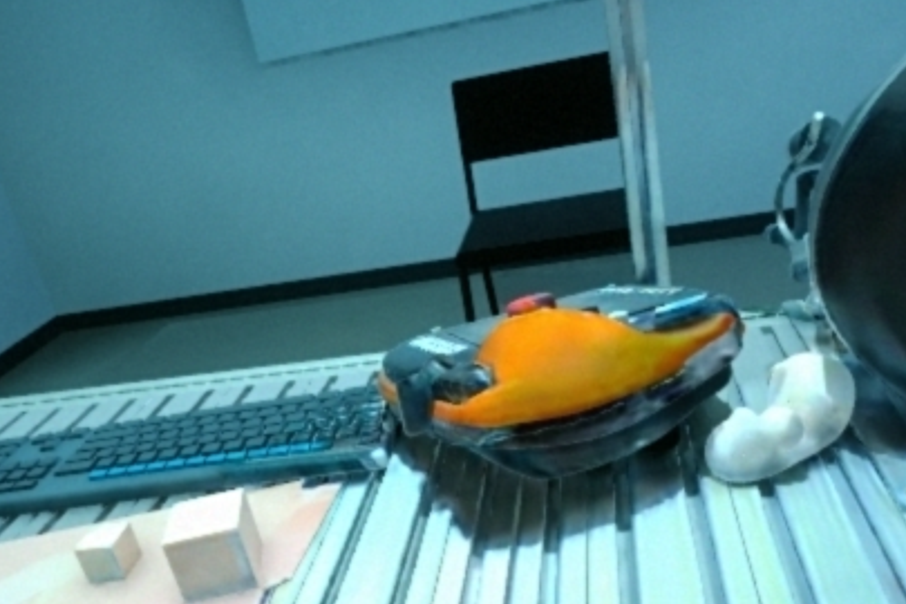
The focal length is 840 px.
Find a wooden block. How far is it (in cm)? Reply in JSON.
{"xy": [229, 533], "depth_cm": 51.9}
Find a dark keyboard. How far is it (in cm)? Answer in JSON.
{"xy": [334, 423], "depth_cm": 69.0}
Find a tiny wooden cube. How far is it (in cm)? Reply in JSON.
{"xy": [112, 555], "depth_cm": 56.7}
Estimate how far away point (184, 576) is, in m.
0.527
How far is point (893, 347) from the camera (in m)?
0.491
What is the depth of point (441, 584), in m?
0.507
